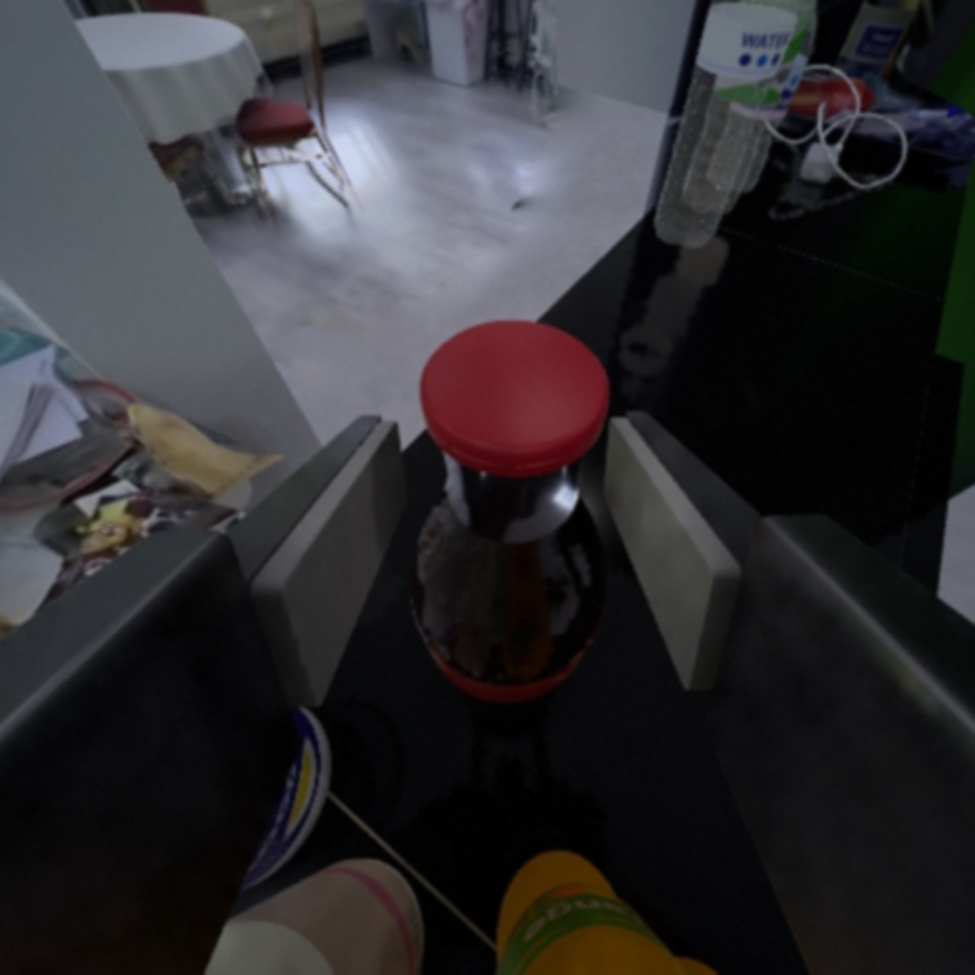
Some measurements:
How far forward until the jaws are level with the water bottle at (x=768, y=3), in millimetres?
Approximately 335 millimetres
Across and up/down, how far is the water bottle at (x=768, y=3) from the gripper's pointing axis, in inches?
Right by 7.5 inches, up by 8.0 inches
